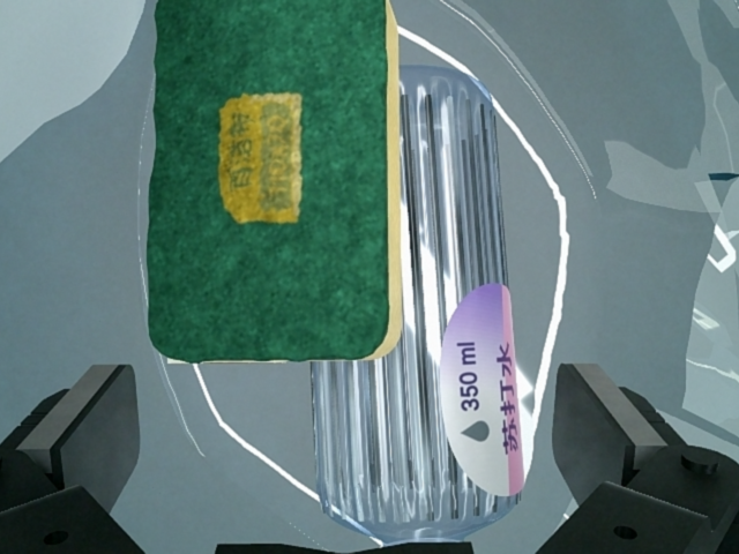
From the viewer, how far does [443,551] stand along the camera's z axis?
0.285 feet

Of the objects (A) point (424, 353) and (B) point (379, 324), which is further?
(A) point (424, 353)

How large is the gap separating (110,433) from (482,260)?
12.6 cm

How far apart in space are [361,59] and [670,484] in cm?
13.7

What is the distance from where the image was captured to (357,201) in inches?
7.48

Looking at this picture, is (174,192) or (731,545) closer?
(731,545)

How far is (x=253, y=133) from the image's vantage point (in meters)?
0.198

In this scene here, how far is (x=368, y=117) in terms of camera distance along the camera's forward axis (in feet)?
0.631

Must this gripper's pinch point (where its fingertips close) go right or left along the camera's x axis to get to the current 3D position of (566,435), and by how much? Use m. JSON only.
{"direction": "right", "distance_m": 0.043}

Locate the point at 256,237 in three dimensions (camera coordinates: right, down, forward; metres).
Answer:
(-0.030, -0.011, 0.194)

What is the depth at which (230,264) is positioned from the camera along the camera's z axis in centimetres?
19.5

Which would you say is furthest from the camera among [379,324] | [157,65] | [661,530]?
[157,65]

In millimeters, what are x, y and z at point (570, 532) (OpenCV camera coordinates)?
(22, 28, 79)

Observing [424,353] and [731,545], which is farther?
[424,353]

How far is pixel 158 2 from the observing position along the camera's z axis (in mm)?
209

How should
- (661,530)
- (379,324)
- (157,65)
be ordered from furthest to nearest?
(157,65) > (379,324) > (661,530)

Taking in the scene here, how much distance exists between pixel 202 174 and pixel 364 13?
6.2cm

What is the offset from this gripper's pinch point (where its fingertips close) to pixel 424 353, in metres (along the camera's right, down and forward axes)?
(0.021, -0.003, 0.057)

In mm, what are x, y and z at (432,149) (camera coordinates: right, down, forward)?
(19, -39, 219)

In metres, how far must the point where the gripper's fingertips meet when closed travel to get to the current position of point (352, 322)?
0.035

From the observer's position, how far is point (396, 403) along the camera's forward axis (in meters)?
0.209

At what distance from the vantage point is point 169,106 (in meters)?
0.204

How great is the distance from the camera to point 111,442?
0.131 m

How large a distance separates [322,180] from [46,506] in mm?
123

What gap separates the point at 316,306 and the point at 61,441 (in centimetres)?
8.7

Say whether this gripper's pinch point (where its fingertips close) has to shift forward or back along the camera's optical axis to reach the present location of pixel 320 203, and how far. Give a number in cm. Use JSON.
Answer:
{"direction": "forward", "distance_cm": 3.8}
